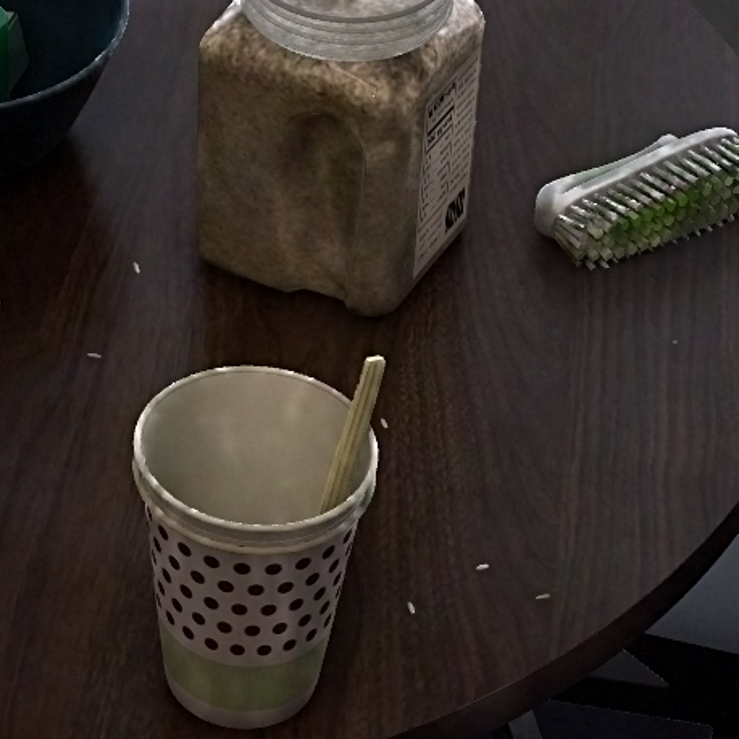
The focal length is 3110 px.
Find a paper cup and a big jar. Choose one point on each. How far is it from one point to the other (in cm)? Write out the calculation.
Paper cup: pixel (223, 436), depth ~ 118.7 cm
Big jar: pixel (355, 199), depth ~ 135.9 cm
Offset across the image ~ 11.6 cm
Depth offset = 135.9 - 118.7 = 17.2 cm
Distance = sqrt(offset across the image**2 + depth offset**2) = sqrt(11.6**2 + 17.2**2) = 20.7 cm
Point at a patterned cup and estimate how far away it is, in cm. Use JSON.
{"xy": [273, 638], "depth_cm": 115.8}
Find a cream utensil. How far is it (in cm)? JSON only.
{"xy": [357, 423], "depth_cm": 113.8}
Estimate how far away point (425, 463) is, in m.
1.318
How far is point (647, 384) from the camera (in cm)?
135.9
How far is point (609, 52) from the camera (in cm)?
155.3
